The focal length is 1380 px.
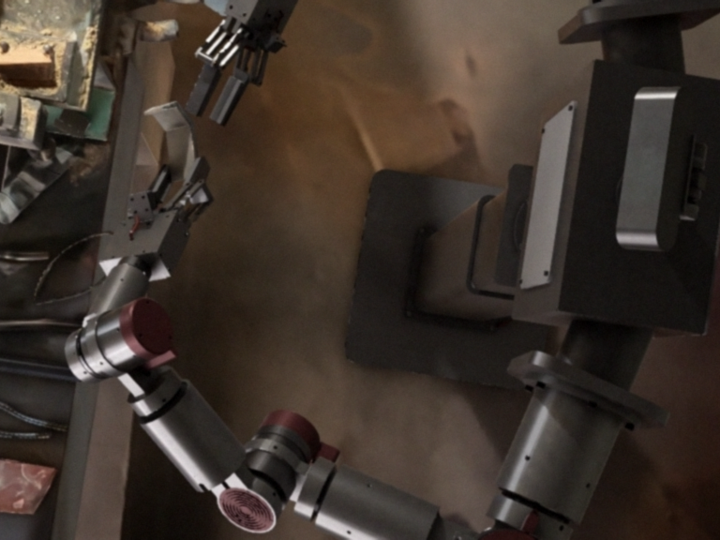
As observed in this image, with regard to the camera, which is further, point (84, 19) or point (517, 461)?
point (84, 19)

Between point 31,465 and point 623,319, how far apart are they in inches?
37.34

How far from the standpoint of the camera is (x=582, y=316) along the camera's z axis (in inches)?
58.58

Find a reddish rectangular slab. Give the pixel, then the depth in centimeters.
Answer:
(32, 485), 198.4 centimeters

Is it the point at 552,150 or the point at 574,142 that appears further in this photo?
the point at 552,150

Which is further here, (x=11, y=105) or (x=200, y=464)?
(x=11, y=105)

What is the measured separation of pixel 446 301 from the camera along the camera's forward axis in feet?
8.158

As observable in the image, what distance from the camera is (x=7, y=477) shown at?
198.5 cm

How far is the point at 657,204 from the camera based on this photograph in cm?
128.3

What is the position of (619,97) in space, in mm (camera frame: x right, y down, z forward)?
(276, -185, 1481)

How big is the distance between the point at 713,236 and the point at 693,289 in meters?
0.061

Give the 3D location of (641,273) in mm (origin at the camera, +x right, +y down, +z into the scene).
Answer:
(298, 3, 1469)

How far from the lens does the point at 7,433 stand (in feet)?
6.514

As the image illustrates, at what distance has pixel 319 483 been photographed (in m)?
1.580

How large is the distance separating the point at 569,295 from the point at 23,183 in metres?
0.898

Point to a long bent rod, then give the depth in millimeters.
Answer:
(22,324), 2000 millimeters

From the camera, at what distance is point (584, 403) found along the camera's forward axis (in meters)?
1.504

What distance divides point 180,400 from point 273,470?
0.498 ft

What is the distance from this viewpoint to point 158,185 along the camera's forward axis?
5.750ft
